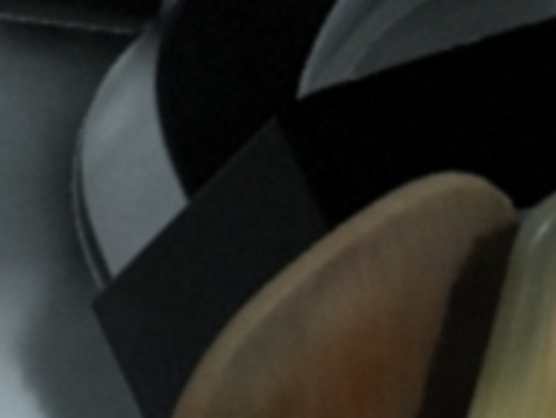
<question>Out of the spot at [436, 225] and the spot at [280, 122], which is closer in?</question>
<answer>spot at [436, 225]</answer>
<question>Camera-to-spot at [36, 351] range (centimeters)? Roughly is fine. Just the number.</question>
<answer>87</answer>
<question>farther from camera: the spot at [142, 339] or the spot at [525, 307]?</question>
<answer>spot at [142, 339]</answer>
